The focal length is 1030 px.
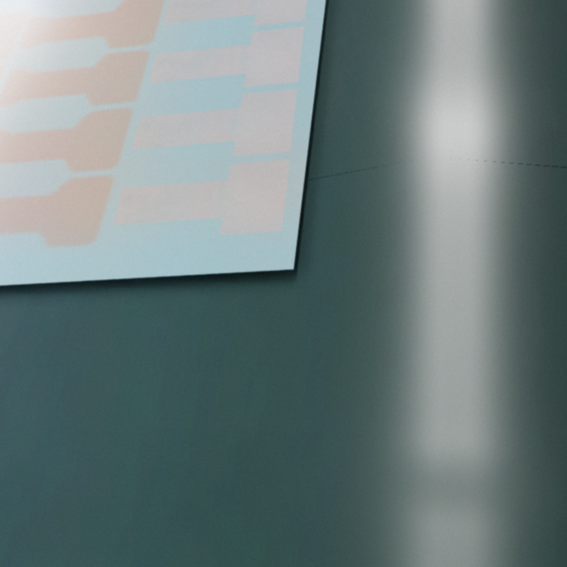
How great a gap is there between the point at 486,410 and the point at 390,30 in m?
0.091

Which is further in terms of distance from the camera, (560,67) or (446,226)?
(560,67)

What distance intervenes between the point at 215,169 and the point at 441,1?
6.2 cm

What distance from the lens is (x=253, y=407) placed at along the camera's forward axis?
15.1 centimetres

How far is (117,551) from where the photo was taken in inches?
5.45

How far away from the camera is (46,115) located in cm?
20.2

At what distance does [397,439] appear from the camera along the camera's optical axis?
0.143 meters

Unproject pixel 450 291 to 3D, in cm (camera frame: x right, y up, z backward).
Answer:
(2.5, -0.1, -15.9)

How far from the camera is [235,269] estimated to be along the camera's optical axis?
16.6 centimetres

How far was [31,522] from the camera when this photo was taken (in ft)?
0.471

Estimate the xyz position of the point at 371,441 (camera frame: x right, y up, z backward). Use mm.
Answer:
(12, -22, -143)

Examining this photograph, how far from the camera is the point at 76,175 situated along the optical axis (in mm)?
189

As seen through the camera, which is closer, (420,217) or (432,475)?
(432,475)

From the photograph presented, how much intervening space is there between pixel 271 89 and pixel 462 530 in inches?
3.79

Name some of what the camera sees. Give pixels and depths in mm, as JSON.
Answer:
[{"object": "light blue sticker sheet", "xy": [37, 103], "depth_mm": 206}, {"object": "pale sticker sheet", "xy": [272, 63], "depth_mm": 201}]

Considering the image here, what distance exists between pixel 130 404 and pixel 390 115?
73 millimetres

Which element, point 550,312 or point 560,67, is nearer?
point 550,312

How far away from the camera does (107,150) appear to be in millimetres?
192
